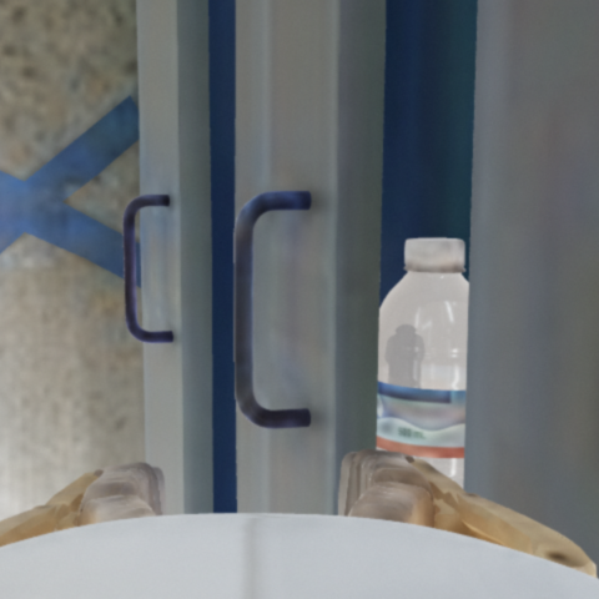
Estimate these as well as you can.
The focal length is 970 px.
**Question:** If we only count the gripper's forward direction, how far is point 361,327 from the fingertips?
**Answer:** About 171 millimeters, forward only.

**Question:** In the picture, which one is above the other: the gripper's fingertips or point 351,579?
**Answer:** The gripper's fingertips appear above point 351,579 in the picture.

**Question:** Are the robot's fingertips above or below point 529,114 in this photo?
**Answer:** In the photo, the robot's fingertips are below point 529,114.

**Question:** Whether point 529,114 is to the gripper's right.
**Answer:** yes

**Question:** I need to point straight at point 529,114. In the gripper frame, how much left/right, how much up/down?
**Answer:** Move 67 millimeters to the right and 86 millimeters up.

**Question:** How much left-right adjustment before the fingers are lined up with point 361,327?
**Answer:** Close to 39 millimeters to the right.

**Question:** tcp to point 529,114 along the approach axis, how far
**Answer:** 45 millimeters more.

